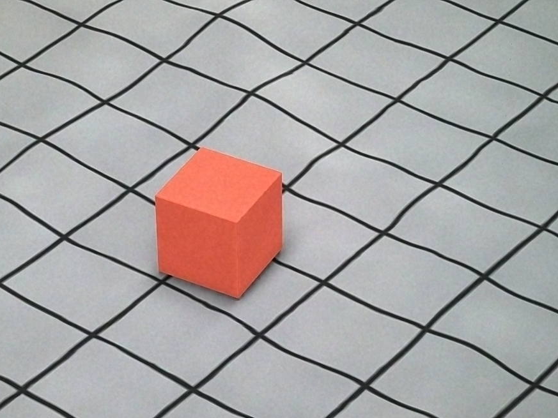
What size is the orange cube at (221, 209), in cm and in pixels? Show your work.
Actual size ~ 5.0 cm
Edge pixels: (198, 284), (238, 158)
Apparent size = sqrt((238 - 198)**2 + (284 - 158)**2) = 132 px
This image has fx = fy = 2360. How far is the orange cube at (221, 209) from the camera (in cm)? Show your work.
Depth = focal length * actual size / apparent size = 2360 * 5.0 / 132 = 89.4 cm
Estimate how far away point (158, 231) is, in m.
0.895
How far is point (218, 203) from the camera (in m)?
0.879
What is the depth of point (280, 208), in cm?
90.4
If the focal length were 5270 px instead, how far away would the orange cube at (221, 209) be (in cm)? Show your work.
Depth = focal length * actual size / apparent size = 5270 * 5.0 / 132 = 199.6 cm
